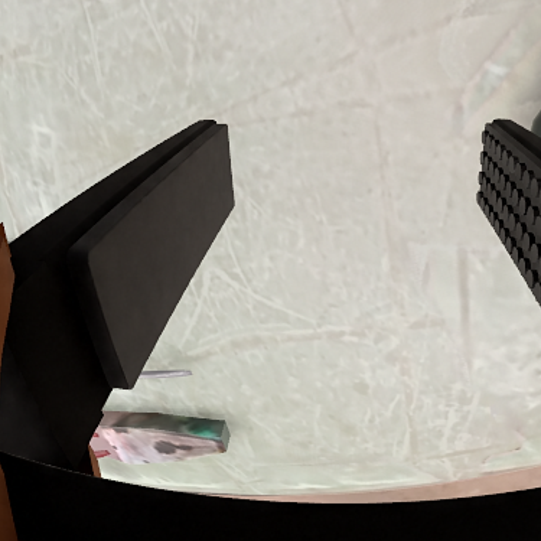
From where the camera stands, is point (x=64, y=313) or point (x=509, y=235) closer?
Point (x=64, y=313), it seems.
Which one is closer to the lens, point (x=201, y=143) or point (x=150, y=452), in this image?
It looks like point (x=201, y=143) is nearer.
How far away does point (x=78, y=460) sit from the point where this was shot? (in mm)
Maybe 50 mm.
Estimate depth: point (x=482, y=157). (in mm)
About 93 mm from the camera.
